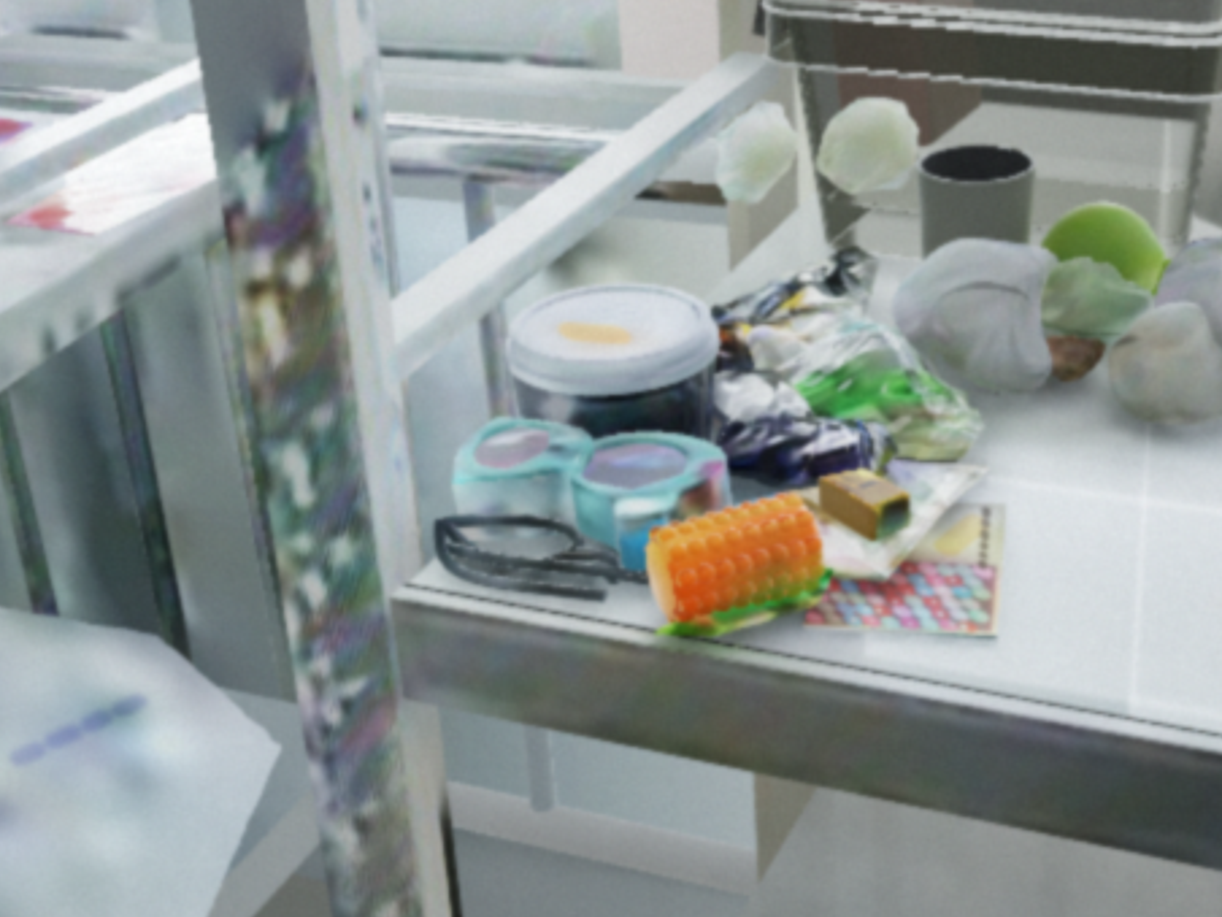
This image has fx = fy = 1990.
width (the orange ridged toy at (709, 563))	4.4 cm
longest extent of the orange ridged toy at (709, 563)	6.7 cm
